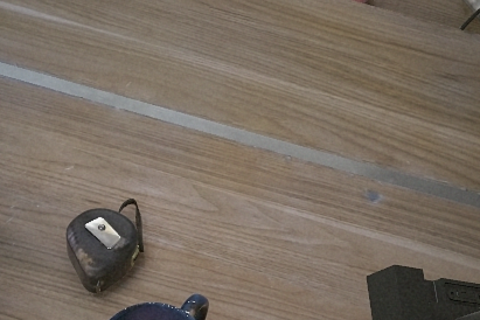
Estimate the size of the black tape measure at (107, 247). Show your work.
Actual size ≈ 7.0 cm
Edges: (97, 208), (116, 282)
Apparent size = √((116 − 97)² + (282 − 208)²) = 76 px
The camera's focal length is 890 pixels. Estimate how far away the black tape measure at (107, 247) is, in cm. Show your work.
Depth = focal length × actual size ÷ apparent size = 890 × 7.0 ÷ 76 = 82.0 cm
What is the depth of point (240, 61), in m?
0.991
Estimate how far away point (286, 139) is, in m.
0.924
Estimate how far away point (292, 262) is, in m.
0.828
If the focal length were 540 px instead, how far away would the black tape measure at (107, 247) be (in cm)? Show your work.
Depth = focal length × actual size ÷ apparent size = 540 × 7.0 ÷ 76 = 49.7 cm
